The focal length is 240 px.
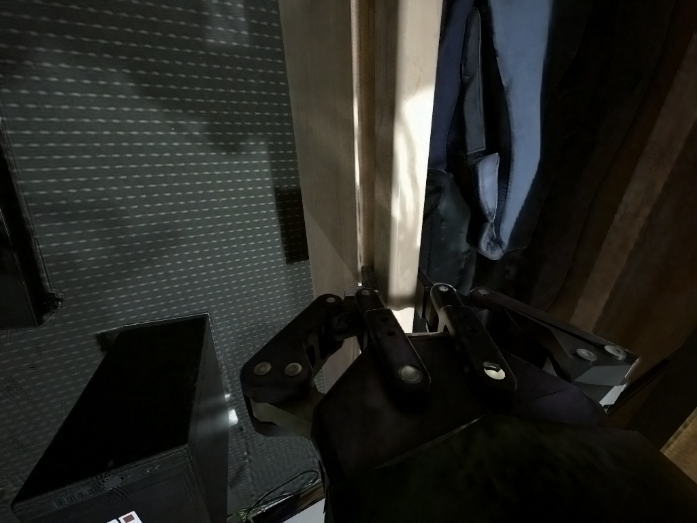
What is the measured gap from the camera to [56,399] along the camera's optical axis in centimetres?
74.8

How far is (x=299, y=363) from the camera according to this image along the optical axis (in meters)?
0.082

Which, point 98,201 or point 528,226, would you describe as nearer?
point 528,226

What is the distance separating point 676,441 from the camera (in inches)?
6.27

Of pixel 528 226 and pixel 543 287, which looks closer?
pixel 528 226

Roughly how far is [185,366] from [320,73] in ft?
2.426

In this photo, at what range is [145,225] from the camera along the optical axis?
2.226ft

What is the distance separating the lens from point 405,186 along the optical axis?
0.381ft

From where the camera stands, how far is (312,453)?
4.533 feet

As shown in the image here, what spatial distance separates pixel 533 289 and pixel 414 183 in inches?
16.80

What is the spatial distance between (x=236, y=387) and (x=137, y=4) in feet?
3.927

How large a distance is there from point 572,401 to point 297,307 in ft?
3.160

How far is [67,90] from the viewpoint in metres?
0.533

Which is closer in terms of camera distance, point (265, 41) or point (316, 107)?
point (316, 107)

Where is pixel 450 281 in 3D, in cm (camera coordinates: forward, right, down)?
(31.1, 13.3, 2.6)

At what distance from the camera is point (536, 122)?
0.214 meters

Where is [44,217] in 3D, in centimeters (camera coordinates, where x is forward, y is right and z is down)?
(59.2, -75.2, -10.9)
